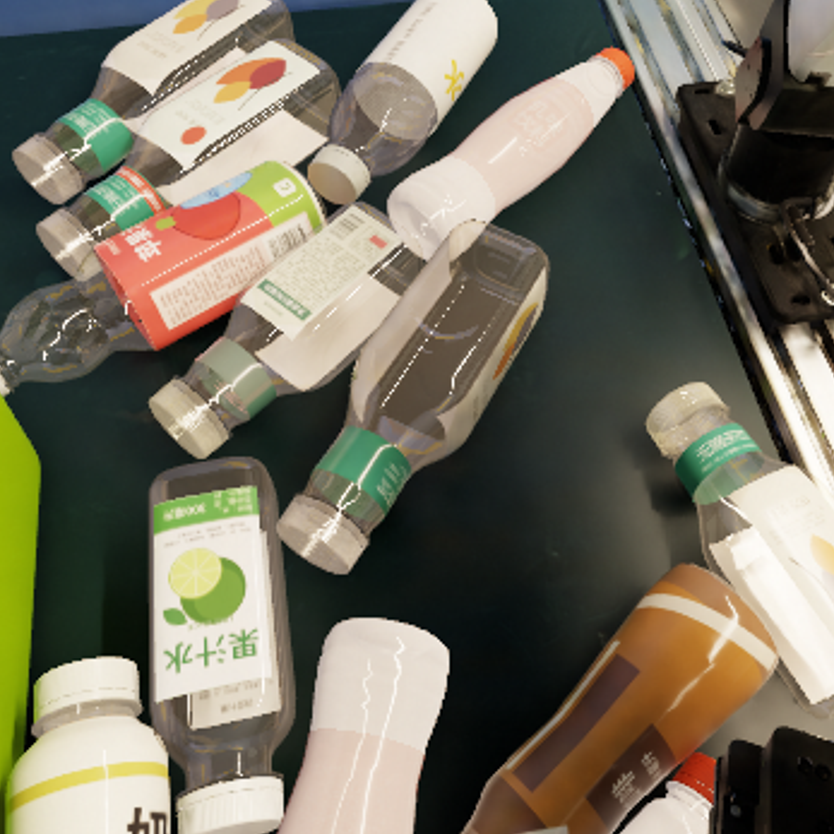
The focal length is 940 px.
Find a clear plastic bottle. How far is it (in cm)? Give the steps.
Position in the image: (258, 364)
Edges: (209, 405), (403, 226)
Span in the image = sqrt((403 - 209)^2 + (405 - 226)^2) = 264 px
Physical span: about 14.0 cm
Depth = focal length * physical span / span in the image = 940 * 14.0 / 264 = 49.8 cm
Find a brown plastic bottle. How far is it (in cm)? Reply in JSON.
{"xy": [681, 650], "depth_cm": 38.6}
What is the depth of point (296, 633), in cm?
43.9
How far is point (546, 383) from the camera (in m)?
0.529
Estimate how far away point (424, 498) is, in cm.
48.3
